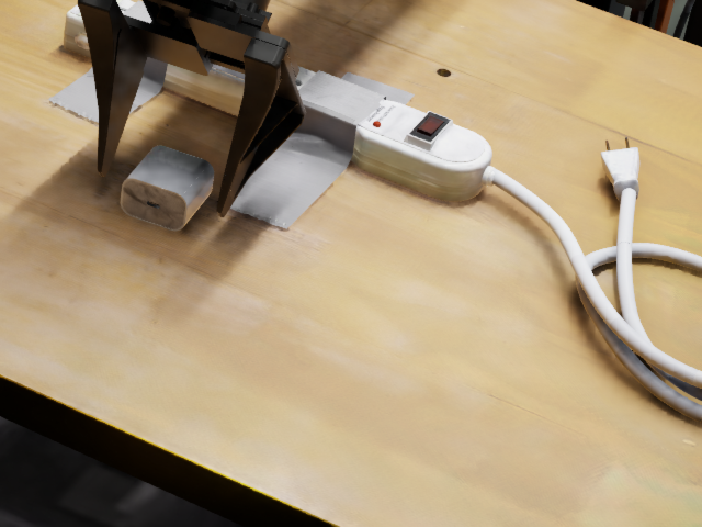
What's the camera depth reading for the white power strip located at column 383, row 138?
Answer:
5.3 feet
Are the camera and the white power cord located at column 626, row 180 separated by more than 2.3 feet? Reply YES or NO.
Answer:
YES
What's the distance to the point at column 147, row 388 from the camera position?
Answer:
4.7 feet
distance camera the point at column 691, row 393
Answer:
4.9 feet
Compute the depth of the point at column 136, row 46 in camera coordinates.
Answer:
5.1 feet
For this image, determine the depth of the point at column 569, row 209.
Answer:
5.4 feet
